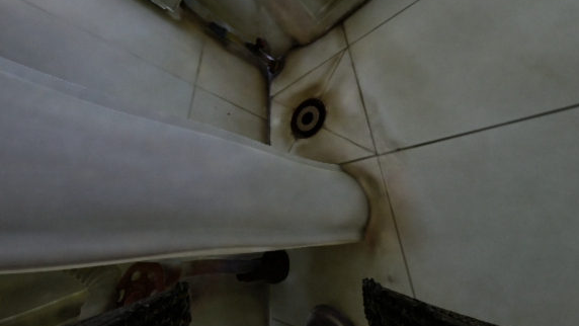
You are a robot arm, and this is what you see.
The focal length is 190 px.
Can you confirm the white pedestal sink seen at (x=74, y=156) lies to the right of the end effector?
No
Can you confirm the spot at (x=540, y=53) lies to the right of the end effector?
Yes
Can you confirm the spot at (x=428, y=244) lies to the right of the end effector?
Yes
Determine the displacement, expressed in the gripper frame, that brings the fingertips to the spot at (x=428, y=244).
8.7 inches to the right, 2.5 inches down and 7.9 inches forward
